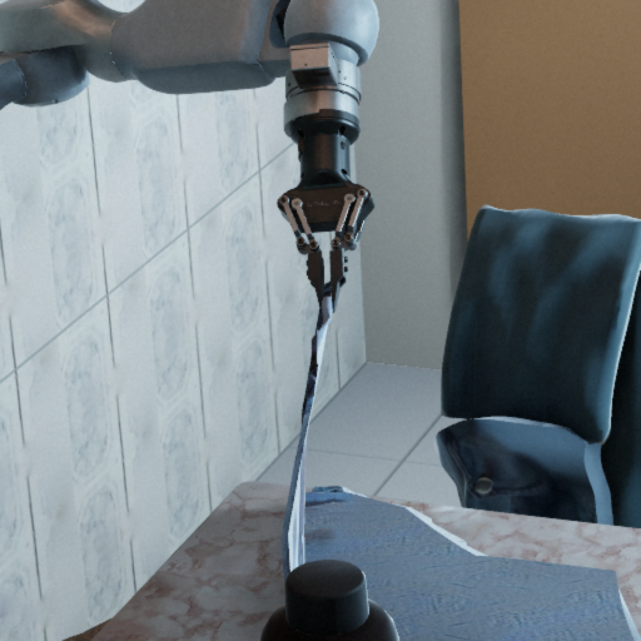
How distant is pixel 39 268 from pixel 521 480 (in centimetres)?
105.0

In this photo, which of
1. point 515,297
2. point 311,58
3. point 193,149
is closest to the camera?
point 311,58

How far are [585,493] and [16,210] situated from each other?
1.082 meters

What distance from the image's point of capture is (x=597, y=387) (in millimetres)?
3005

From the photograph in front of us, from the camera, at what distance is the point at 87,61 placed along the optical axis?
2.685 m

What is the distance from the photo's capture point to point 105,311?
13.231 ft

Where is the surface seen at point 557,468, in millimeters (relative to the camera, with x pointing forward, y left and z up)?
(3037, -282, -176)

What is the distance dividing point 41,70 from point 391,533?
619 millimetres

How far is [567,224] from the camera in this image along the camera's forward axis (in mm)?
2998

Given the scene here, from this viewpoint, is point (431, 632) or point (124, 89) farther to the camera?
point (124, 89)

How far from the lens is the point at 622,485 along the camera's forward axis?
3.139m

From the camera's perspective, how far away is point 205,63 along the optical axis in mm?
2585

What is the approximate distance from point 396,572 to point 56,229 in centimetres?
133.5

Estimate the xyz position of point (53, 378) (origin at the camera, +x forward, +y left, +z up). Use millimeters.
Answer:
(3889, 406, -89)

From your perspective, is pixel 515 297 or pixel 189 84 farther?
pixel 515 297

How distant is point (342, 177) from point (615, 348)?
24.24 inches

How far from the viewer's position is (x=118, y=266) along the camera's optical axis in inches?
159.79

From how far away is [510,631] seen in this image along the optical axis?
8.369 ft

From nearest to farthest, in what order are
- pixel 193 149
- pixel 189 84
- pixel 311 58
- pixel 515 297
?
pixel 311 58 < pixel 189 84 < pixel 515 297 < pixel 193 149

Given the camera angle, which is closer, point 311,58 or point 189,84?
point 311,58

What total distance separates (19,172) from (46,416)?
393 millimetres

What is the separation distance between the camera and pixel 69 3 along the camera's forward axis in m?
2.684

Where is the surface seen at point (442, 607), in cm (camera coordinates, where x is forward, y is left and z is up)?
(260.3, -12.4, -29.2)
